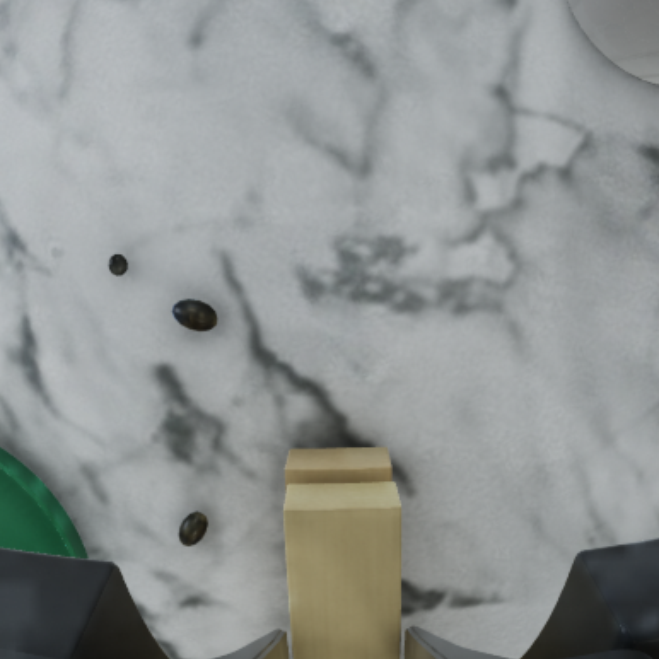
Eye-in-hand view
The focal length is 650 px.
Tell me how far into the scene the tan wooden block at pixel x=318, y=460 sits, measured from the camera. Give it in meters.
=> about 0.157 m
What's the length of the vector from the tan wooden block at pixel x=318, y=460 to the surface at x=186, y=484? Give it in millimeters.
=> about 39 mm
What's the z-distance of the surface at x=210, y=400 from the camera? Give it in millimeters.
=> about 165 mm
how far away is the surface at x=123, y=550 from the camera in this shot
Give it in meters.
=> about 0.173 m
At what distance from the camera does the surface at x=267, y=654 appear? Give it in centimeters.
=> about 11.3 cm
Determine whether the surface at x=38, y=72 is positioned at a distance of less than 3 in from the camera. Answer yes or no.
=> no
